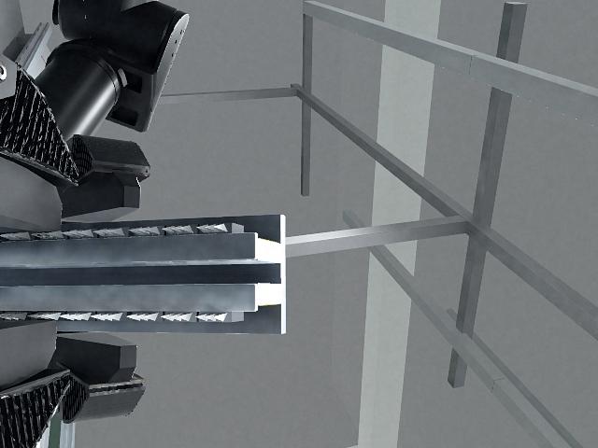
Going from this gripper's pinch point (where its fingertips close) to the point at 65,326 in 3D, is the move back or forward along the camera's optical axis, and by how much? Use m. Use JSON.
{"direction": "forward", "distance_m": 0.022}

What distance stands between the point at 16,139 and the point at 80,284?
0.077 metres

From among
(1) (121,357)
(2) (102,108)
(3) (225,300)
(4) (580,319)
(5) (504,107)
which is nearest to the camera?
(3) (225,300)

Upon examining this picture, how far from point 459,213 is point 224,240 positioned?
5.299 ft

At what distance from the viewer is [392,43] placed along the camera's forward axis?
1.568m

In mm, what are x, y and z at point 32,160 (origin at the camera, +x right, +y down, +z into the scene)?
(-69, -17, 155)

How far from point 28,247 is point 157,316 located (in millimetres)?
51

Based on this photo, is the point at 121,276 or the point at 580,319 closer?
the point at 121,276

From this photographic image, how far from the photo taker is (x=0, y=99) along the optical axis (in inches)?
5.57

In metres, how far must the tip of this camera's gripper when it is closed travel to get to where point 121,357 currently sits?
0.068

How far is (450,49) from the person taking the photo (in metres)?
1.305

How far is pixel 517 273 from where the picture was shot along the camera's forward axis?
4.849 feet

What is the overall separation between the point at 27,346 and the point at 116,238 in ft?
0.129

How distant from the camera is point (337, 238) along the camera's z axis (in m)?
1.567

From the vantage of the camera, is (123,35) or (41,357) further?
(123,35)

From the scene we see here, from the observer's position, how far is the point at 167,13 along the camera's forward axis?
637 millimetres

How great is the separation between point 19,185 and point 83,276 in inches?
2.43

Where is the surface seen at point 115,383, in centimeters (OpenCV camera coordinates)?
(-7.7, 6.7, 25.2)

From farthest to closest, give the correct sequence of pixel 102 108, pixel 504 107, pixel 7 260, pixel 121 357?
pixel 504 107
pixel 102 108
pixel 121 357
pixel 7 260

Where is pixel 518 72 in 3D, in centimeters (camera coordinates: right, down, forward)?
(40.1, -27.8, 109.7)

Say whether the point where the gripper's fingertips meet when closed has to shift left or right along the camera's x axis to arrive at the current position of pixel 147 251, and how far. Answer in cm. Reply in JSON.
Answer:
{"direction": "right", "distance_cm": 3.4}

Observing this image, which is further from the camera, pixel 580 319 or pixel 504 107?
pixel 504 107

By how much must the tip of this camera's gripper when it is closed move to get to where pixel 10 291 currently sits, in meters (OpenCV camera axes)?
(-0.013, 0.005, 0.002)

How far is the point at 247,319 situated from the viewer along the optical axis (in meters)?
0.193

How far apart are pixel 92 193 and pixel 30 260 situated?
0.280 ft

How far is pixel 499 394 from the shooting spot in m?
1.640

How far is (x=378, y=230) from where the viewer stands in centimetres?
161.0
